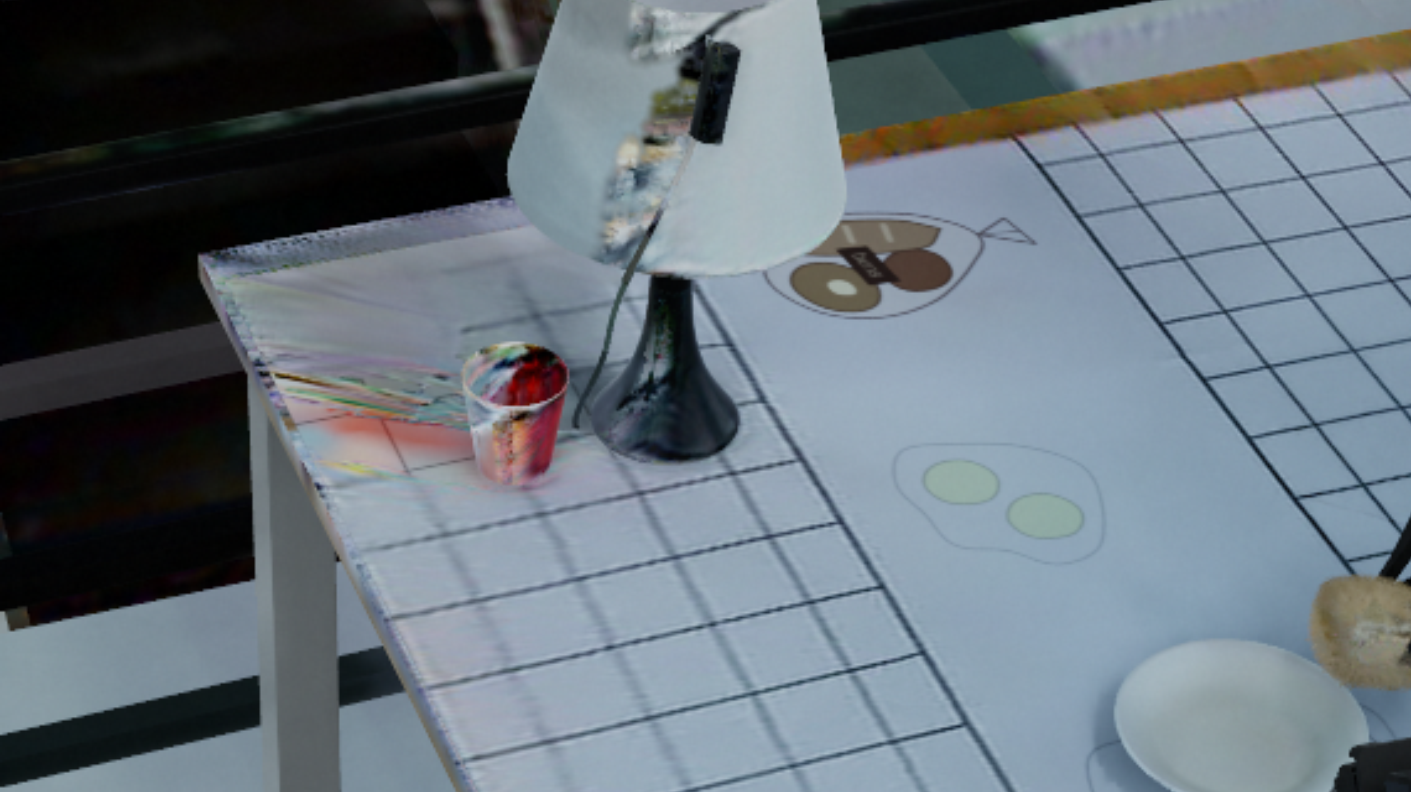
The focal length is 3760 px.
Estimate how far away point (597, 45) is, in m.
2.30
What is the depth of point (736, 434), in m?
2.54
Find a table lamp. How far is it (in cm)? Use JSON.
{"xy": [743, 77], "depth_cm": 229.6}
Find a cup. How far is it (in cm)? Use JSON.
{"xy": [506, 424], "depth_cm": 244.1}
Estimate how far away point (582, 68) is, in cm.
231.4
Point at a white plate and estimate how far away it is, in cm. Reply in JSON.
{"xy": [1196, 718], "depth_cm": 233.9}
